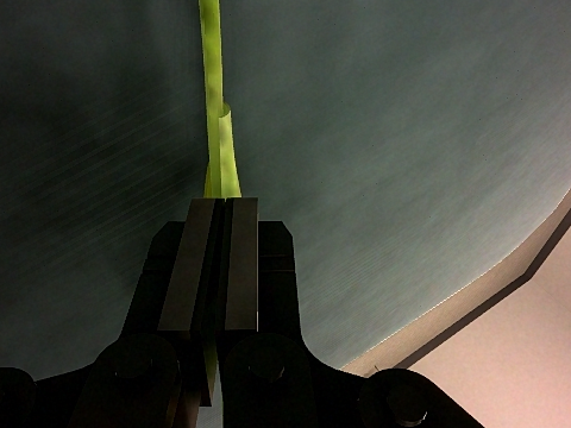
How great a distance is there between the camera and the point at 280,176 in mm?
143

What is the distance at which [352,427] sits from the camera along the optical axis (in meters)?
0.06

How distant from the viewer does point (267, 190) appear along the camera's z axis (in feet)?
0.47

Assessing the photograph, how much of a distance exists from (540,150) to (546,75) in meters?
0.07

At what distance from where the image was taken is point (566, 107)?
0.24m

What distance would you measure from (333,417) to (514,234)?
1.114 feet

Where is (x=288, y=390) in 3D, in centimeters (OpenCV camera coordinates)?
(0.0, 2.4, 6.2)

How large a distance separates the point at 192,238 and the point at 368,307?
8.12 inches

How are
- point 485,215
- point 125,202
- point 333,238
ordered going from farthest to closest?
point 485,215 → point 333,238 → point 125,202

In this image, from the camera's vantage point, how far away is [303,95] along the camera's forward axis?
12.5 centimetres

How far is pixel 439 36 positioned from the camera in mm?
142

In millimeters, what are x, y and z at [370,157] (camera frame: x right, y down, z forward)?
(30, -20, 166)

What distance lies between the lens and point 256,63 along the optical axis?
0.357 ft

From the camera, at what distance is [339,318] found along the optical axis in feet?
0.85

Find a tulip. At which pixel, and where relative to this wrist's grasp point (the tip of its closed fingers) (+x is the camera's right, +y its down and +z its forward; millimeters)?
(225,181), offset (0, -15, 2)

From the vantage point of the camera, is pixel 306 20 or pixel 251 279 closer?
pixel 251 279

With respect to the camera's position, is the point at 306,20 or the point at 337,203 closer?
the point at 306,20

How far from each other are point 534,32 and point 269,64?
0.12 m
